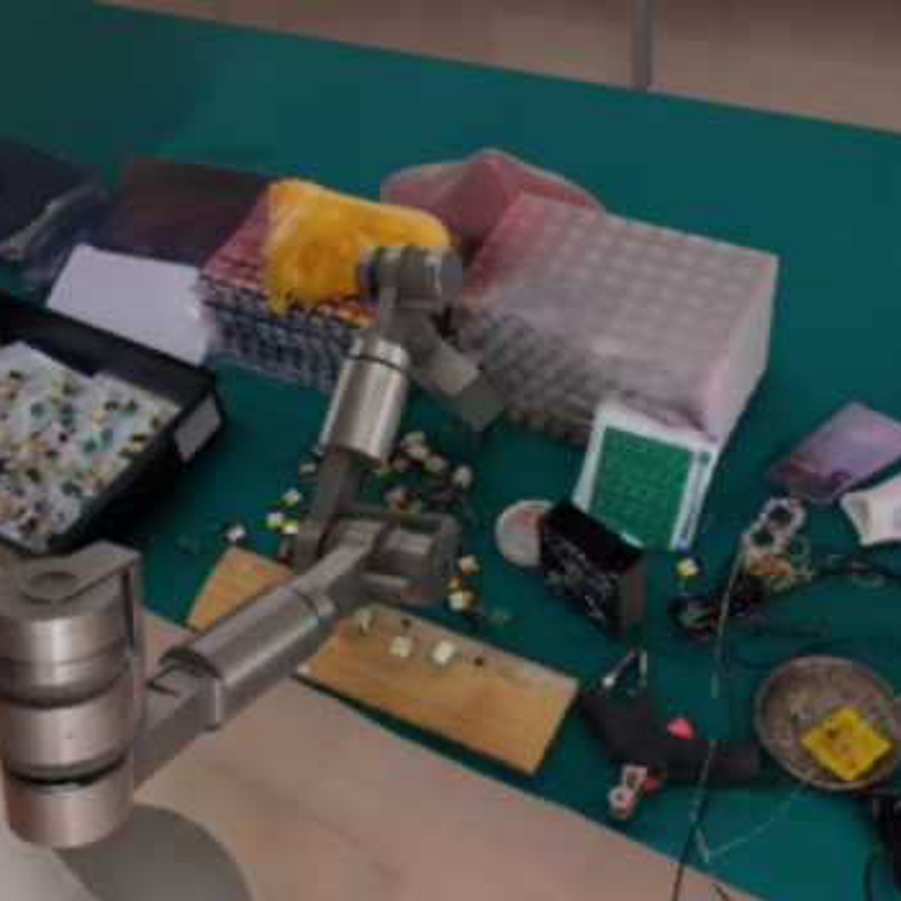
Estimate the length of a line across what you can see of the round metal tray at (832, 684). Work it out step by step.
Physical size: about 13.8 cm
Edge pixels: (832, 657), (832, 788)
Size in pixels = 788 - 657 = 131 px
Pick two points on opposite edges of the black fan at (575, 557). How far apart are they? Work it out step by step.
Physical size: about 14.2 cm
Edge pixels: (536, 530), (643, 604)
Size in pixels = sqrt((643 - 536)^2 + (604 - 530)^2) = 130 px
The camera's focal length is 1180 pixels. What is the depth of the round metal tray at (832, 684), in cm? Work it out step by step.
Depth = focal length * physical size / size in pixels = 1180 * 13.8 / 131 = 124.3 cm
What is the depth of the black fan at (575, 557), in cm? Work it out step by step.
Depth = focal length * physical size / size in pixels = 1180 * 14.2 / 130 = 128.9 cm
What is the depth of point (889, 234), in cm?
168.4
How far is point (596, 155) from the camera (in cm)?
190.8
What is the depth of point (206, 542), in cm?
147.6
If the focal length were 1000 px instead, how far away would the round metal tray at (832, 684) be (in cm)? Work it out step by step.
Depth = focal length * physical size / size in pixels = 1000 * 13.8 / 131 = 105.3 cm
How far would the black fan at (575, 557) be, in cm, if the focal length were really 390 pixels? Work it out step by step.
Depth = focal length * physical size / size in pixels = 390 * 14.2 / 130 = 42.6 cm
